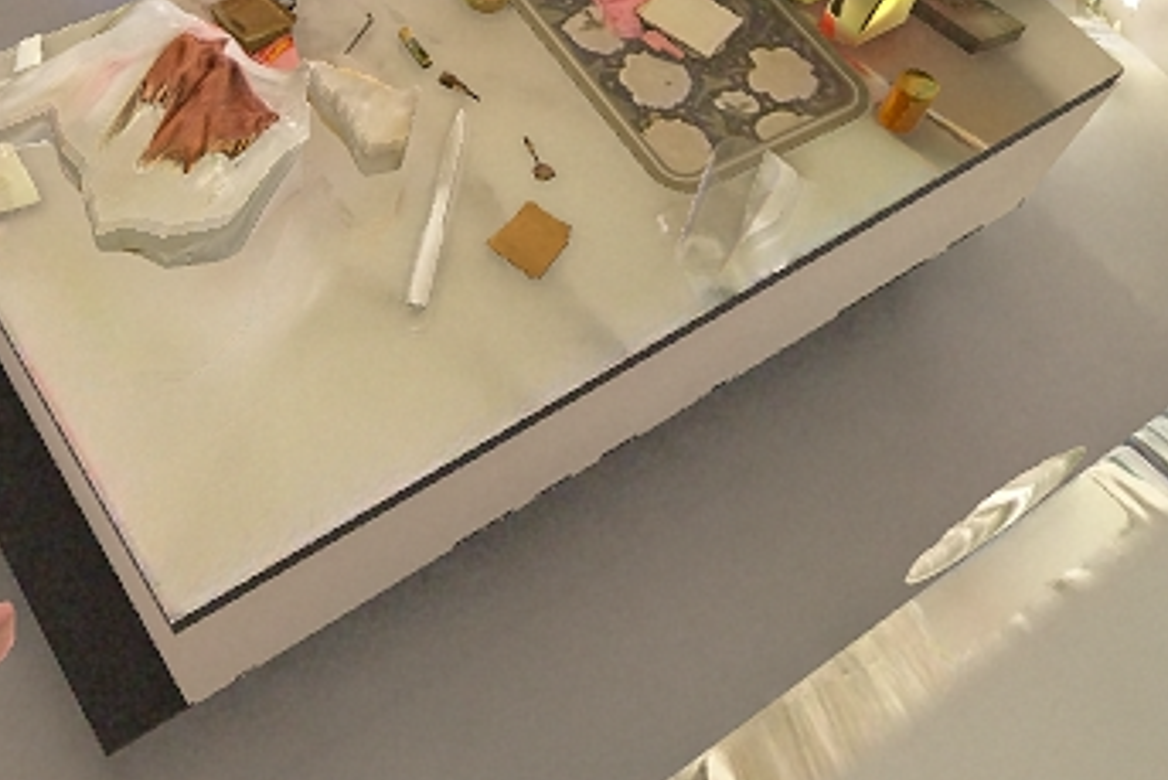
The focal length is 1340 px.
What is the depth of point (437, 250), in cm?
133.0
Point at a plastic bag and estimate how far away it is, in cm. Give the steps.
Location: (243, 192)
Edge pixels: (27, 67), (282, 204)
Apparent span = sqrt((282 - 27)^2 + (204 - 67)^2) = 289 px
True span ≈ 29.9 cm
Distance from the camera = focal length * true span / apparent span = 1340 * 29.9 / 289 = 138.6 cm
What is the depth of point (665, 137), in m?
1.451
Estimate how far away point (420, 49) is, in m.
1.465
